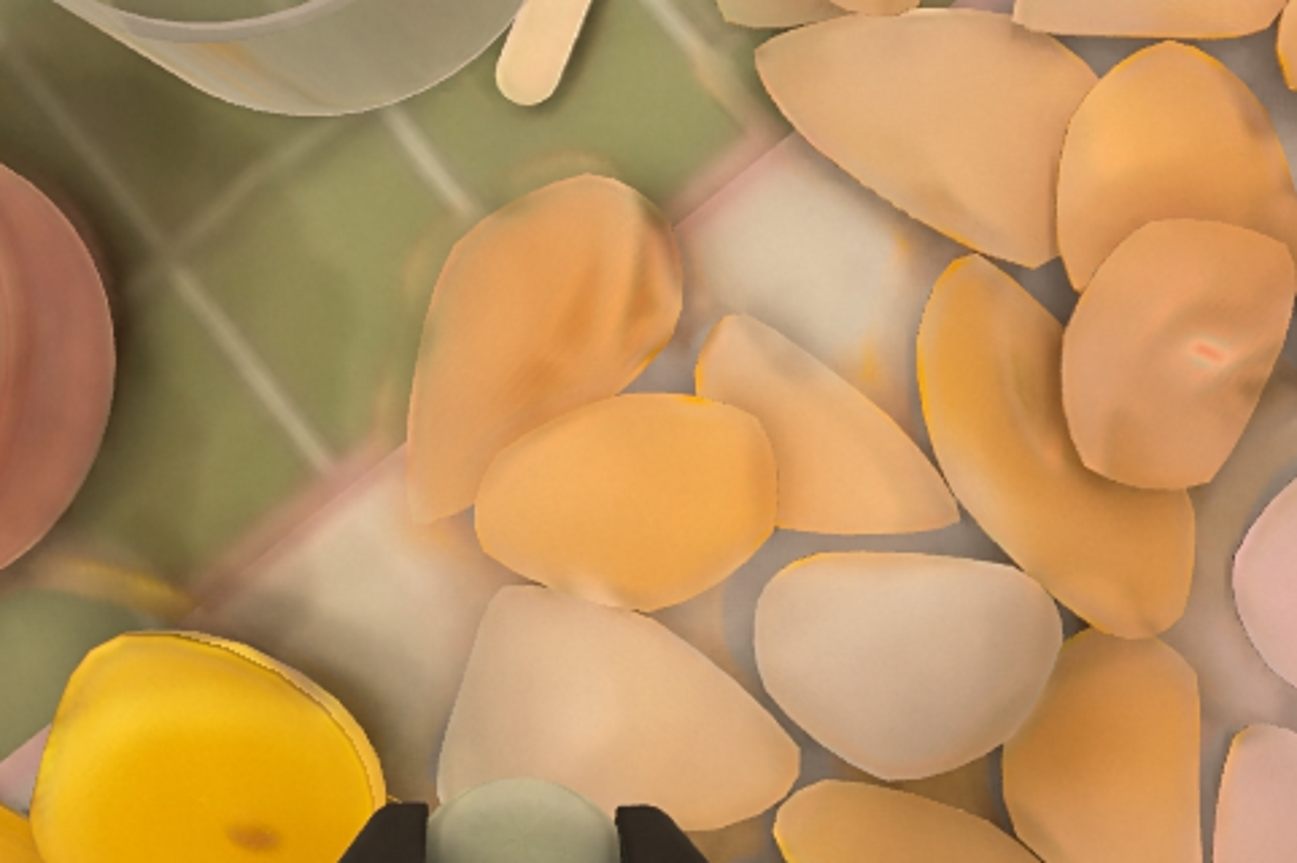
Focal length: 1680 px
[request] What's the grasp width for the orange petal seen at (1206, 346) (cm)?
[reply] 2.7 cm
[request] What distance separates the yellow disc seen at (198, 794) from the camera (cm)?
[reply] 22.8 cm
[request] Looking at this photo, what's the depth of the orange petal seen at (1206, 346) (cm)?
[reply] 22.2 cm
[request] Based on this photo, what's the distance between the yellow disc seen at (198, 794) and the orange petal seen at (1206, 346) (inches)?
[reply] 5.8 in
